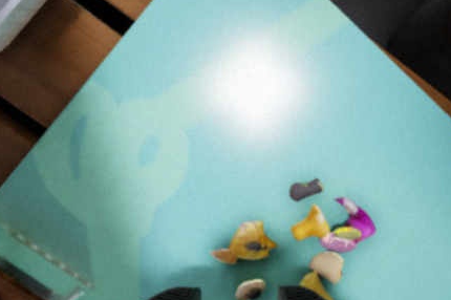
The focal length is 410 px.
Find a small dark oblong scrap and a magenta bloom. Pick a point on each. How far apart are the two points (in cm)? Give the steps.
Small dark oblong scrap: pixel (298, 188), depth: about 21.6 cm
Magenta bloom: pixel (367, 225), depth: about 21.6 cm
Difference in the image plane: about 4.1 cm
Depth difference = 21.6 - 21.6 = 0.0 cm
Total distance = sqrt(difference in the image plane^2 + depth difference^2) = sqrt(4.1^2 + 0.0^2) = 4.1 cm
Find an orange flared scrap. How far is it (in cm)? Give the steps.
Pixel: (300, 232)
Edges: (298, 241), (324, 215)
Apparent size = sqrt((324 - 298)^2 + (241 - 215)^2) = 37 px
Physical size: about 1.9 cm
Depth = focal length * physical size / apparent size = 410 * 1.9 / 37 = 21.1 cm
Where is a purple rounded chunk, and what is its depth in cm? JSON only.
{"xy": [344, 239], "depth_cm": 21.6}
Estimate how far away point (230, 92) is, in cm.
21.5
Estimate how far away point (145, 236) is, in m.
0.226
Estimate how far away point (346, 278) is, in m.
0.230
